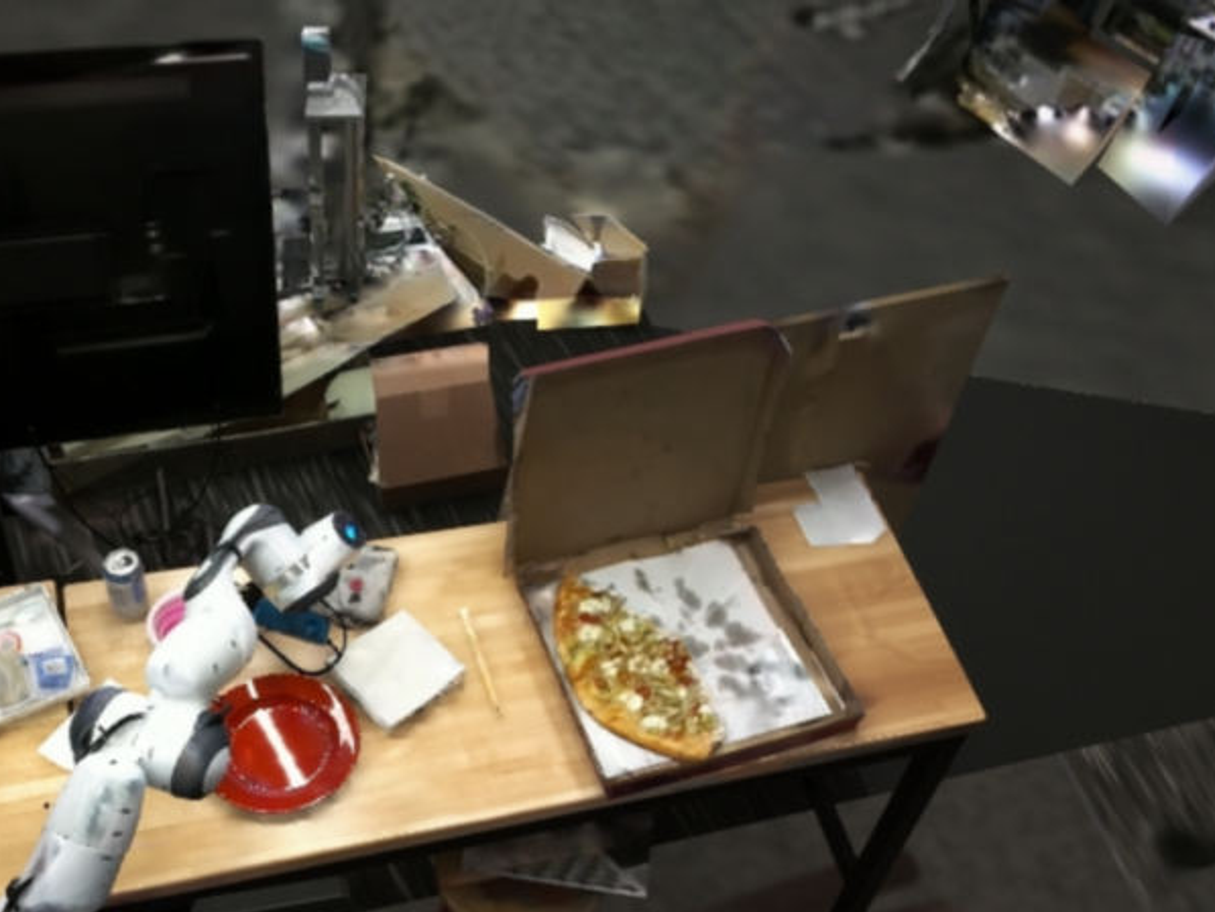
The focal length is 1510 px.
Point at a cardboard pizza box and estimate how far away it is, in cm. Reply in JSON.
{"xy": [635, 414], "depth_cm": 260.8}
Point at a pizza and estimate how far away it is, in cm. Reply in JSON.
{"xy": [609, 646], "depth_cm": 262.9}
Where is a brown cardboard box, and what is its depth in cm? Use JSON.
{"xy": [465, 454], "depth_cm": 394.1}
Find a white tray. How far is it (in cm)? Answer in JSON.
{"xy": [47, 628], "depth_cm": 253.8}
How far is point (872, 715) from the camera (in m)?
2.621
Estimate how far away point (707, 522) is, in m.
2.837
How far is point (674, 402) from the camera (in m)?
2.628
